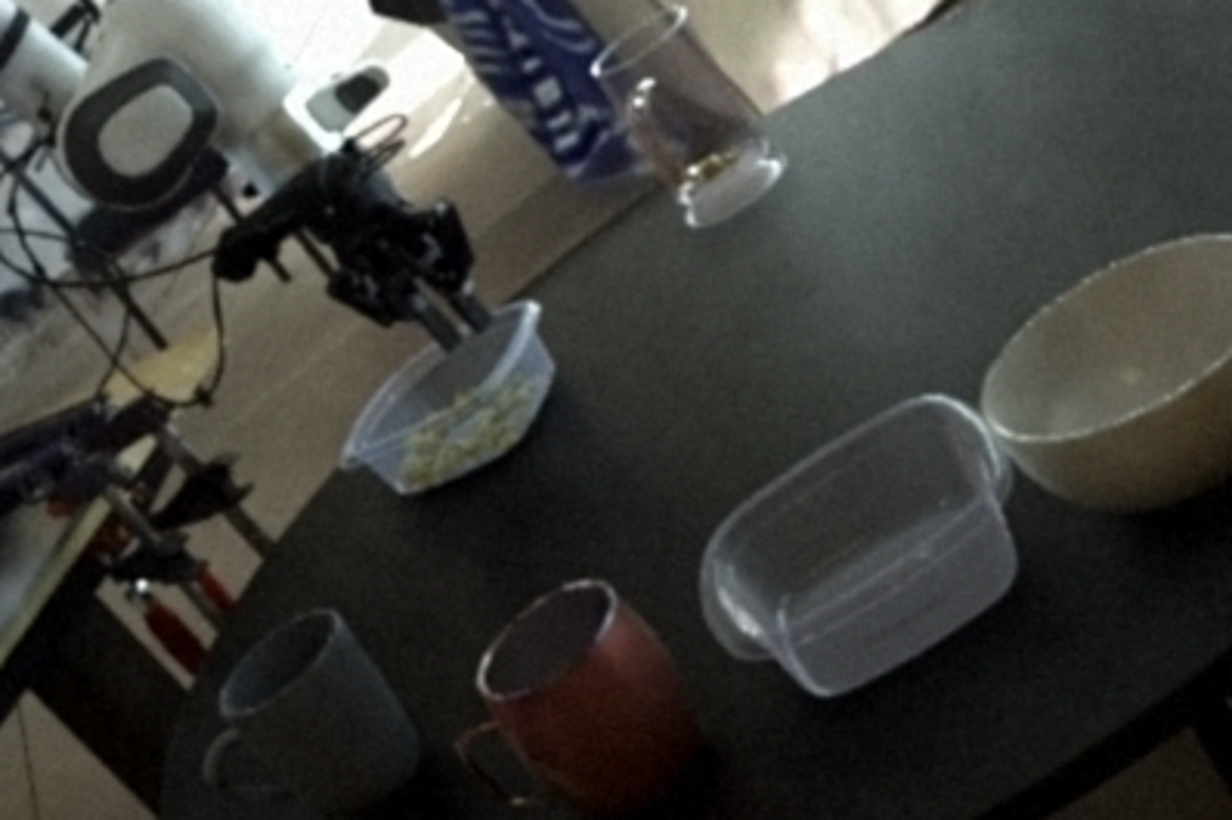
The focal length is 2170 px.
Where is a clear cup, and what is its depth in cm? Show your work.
Location: (704, 150)
Edges: (630, 31), (745, 204)
Size in pixels = sqrt((745 - 630)**2 + (204 - 31)**2) = 208 px
Real size ~ 17.3 cm
Distance from the camera = focal length * real size / size in pixels = 2170 * 17.3 / 208 = 180.5 cm
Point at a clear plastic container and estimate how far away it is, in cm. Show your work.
Location: (518, 379)
Edges: (354, 466), (544, 353)
Size in pixels = sqrt((544 - 354)**2 + (466 - 353)**2) = 221 px
Real size ~ 17.1 cm
Distance from the camera = focal length * real size / size in pixels = 2170 * 17.1 / 221 = 167.9 cm
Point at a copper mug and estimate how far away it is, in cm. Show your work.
Location: (617, 700)
Edges: (498, 636), (663, 801)
Size in pixels = sqrt((663 - 498)**2 + (801 - 636)**2) = 233 px
Real size ~ 12.6 cm
Distance from the camera = focal length * real size / size in pixels = 2170 * 12.6 / 233 = 117.3 cm
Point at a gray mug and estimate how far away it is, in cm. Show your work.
Location: (360, 772)
Edges: (223, 795), (384, 680)
Size in pixels = sqrt((384 - 223)**2 + (795 - 680)**2) = 198 px
Real size ~ 11.8 cm
Distance from the camera = focal length * real size / size in pixels = 2170 * 11.8 / 198 = 129.3 cm
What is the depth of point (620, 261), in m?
1.824
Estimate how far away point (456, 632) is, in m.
1.435
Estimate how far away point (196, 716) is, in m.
1.578
